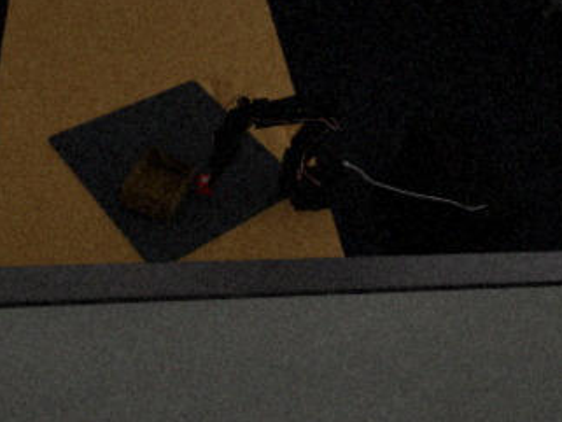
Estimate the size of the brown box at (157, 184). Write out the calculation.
Physical size ≈ 11.3 cm
Endpoints: (131, 172), (183, 196)
Apparent size = √((183 - 131)² + (196 - 172)²) = 57 px
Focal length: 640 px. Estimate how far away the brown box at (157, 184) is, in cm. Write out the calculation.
Depth = focal length · physical size / apparent size = 640 · 11.3 / 57 = 126.9 cm
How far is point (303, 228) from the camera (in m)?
1.27
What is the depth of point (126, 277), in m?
0.62
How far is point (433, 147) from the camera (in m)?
2.02
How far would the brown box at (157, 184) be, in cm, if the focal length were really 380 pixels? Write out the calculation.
Depth = focal length · physical size / apparent size = 380 · 11.3 / 57 = 75.3 cm
